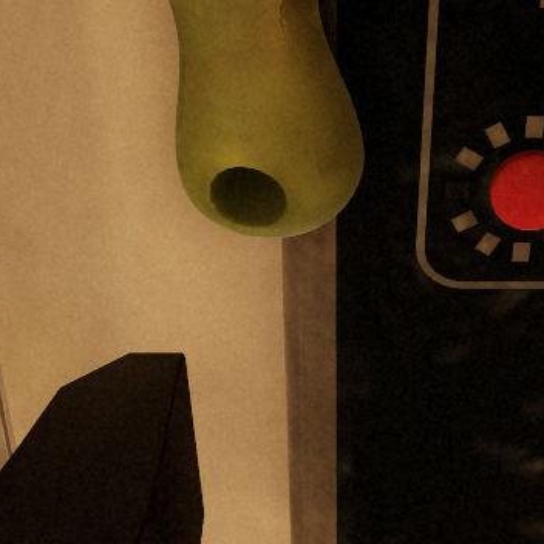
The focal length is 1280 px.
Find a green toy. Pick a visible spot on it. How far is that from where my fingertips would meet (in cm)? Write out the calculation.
Where the fingertips would meet: at (401, 422), depth ≈ 14.0 cm
Green toy: at (261, 135), depth ≈ 14.5 cm
Ahead = object depth - fingertip depth = 14.5 - 14.0 = 0.5 cm
Right of the fingertips ≈ -1.6 cm
Down from the fingertips ≈ -3.2 cm
Total distance = √(ahead² + right² + down²) = √(0.5² + (-1.6)² + (-3.2)²) = 3.6 cm
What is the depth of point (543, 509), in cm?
20.9
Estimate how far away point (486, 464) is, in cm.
20.2
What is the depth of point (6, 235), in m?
0.180
